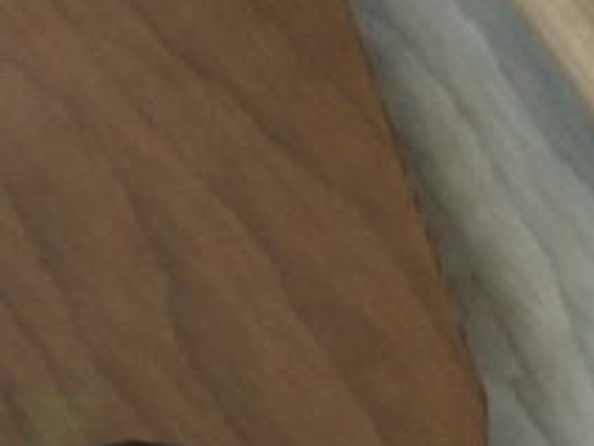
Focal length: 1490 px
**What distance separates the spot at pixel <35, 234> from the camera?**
I'd say 10 cm.

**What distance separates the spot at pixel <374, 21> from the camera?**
I'd say 12 cm.

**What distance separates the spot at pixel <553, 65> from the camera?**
I'd say 12 cm.

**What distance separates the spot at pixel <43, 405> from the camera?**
I'd say 10 cm.

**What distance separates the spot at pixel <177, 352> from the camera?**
I'd say 10 cm.

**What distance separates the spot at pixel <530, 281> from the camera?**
I'd say 12 cm.

